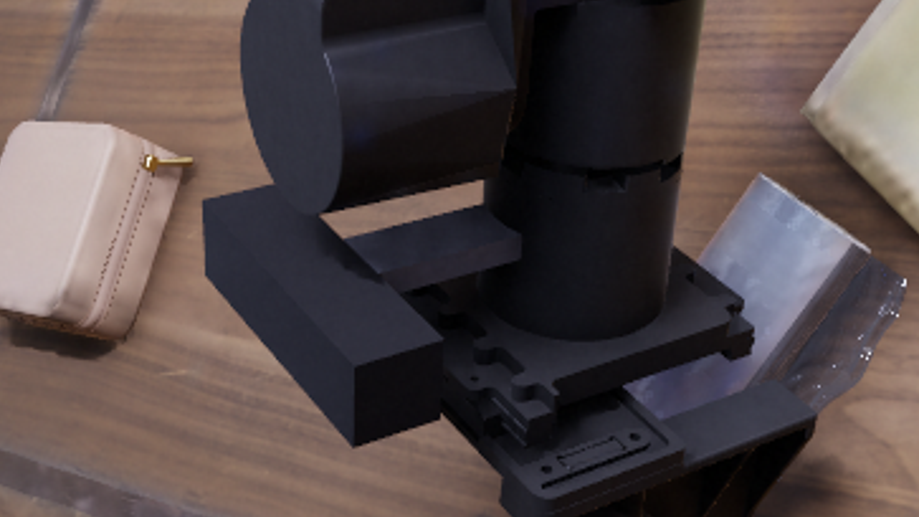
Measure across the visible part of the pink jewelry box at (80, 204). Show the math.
True size ≈ 10.8 cm
Edge pixels: (36, 326), (109, 124)
Size in pixels = √((109 − 36)² + (326 − 124)²) = 215 px
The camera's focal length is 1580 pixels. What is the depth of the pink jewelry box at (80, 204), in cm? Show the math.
Depth = focal length × true size / size in pixels = 1580 × 10.8 / 215 = 79.4 cm
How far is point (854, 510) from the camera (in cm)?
51.1
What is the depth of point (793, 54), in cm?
58.5
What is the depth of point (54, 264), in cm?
76.2
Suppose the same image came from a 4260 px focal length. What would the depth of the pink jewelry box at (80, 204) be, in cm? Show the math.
Depth = focal length × true size / size in pixels = 4260 × 10.8 / 215 = 214.0 cm
